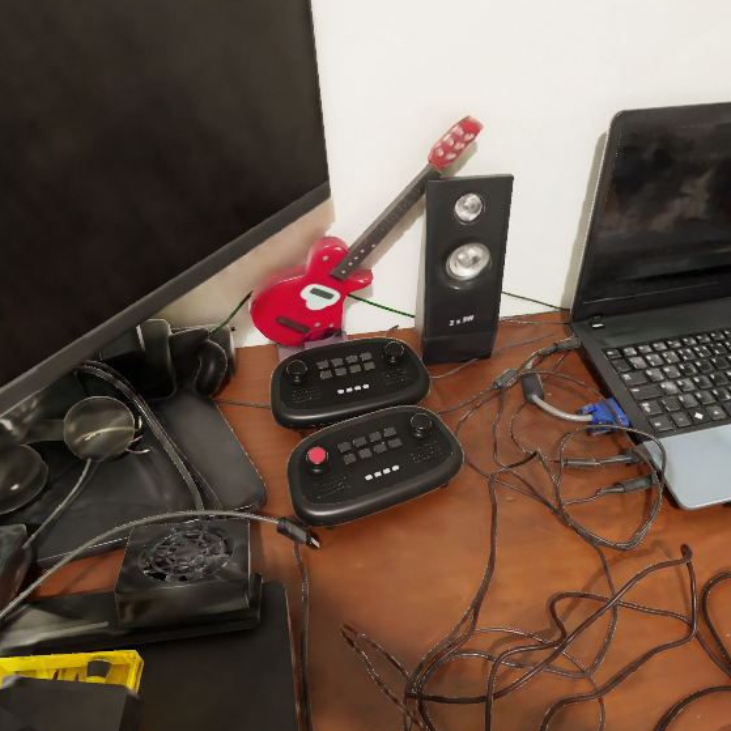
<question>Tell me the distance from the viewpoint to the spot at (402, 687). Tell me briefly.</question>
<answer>Close to 442 mm.</answer>
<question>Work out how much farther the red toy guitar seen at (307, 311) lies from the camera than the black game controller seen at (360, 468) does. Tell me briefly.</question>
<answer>The red toy guitar seen at (307, 311) sits 97 mm further back.</answer>
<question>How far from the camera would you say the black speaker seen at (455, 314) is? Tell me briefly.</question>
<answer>I'd estimate 610 mm.</answer>
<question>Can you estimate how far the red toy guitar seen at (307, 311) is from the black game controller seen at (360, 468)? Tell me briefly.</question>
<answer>It's about 177 mm.</answer>
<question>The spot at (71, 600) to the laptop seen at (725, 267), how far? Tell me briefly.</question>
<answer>Around 688 mm.</answer>
